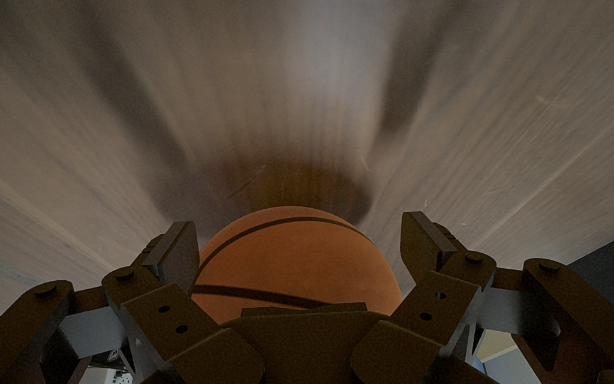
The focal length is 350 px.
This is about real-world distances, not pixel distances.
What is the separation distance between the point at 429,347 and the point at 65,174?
0.177 m

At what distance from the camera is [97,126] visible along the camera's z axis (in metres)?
0.142

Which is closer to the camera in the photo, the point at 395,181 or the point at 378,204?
the point at 395,181

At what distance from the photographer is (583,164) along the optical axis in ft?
0.595

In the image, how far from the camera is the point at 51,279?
0.957ft

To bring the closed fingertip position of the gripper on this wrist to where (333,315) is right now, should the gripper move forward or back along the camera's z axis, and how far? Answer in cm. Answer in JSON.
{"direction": "back", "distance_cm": 7.0}

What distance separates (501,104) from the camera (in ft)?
0.463

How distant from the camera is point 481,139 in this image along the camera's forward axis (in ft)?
0.525

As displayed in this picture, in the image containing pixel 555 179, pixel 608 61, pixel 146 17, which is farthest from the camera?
pixel 555 179

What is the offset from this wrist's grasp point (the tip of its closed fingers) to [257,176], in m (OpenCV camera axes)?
(-0.022, -0.025, 0.023)

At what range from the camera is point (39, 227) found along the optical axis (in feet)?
0.697

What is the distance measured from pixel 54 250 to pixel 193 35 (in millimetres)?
211

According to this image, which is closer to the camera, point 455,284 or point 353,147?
point 455,284

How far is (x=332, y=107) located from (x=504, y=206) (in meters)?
0.142

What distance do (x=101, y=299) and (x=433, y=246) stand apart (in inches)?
3.94

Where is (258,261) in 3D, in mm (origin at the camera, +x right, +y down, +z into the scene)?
(-20, 28, 143)

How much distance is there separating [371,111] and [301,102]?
0.028 metres

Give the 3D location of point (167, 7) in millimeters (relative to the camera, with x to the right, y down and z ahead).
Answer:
(-40, -53, 101)

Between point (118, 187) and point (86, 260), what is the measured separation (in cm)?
11.8

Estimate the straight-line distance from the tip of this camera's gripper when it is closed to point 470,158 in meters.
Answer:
0.091

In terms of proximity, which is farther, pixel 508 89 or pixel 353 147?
pixel 353 147

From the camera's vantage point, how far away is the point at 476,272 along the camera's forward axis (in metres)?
0.097

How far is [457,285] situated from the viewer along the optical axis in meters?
0.083

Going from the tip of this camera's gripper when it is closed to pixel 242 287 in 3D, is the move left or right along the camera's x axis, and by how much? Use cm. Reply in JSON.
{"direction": "left", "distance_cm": 2.2}

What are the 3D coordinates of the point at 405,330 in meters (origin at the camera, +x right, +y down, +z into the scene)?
(0.019, 0.026, 0.066)

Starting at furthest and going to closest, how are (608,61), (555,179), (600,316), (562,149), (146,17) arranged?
(555,179), (562,149), (608,61), (146,17), (600,316)

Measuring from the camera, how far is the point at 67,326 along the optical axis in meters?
0.093
